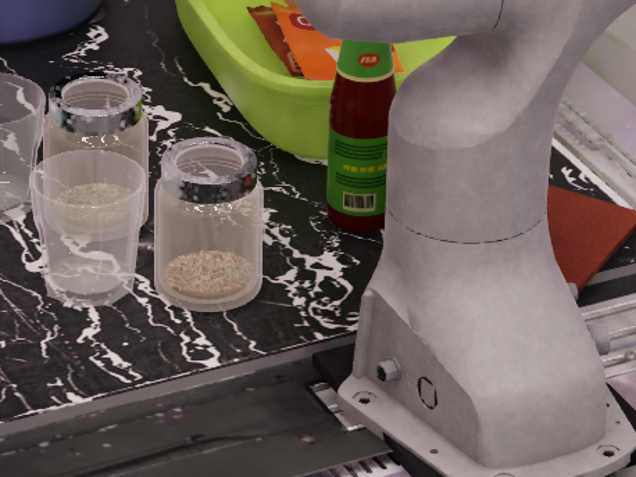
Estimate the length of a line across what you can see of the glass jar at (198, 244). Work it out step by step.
True size ≈ 7.8 cm
Edges: (154, 244), (262, 245)
Size in pixels = sqrt((262 - 154)^2 + (245 - 244)^2) = 108 px
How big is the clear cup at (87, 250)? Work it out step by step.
True size ≈ 11.5 cm
Edges: (87, 149), (87, 306)
Size in pixels = 306 - 149 = 157 px
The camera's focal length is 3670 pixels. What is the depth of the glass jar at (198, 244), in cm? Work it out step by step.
Depth = focal length * true size / size in pixels = 3670 * 7.8 / 108 = 265.1 cm
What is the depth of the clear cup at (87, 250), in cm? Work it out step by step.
Depth = focal length * true size / size in pixels = 3670 * 11.5 / 157 = 268.8 cm
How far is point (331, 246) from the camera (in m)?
2.75
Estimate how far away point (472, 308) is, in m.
2.47
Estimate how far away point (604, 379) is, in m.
2.48
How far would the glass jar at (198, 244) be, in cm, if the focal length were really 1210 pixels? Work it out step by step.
Depth = focal length * true size / size in pixels = 1210 * 7.8 / 108 = 87.4 cm
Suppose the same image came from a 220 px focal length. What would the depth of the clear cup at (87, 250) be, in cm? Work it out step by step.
Depth = focal length * true size / size in pixels = 220 * 11.5 / 157 = 16.1 cm
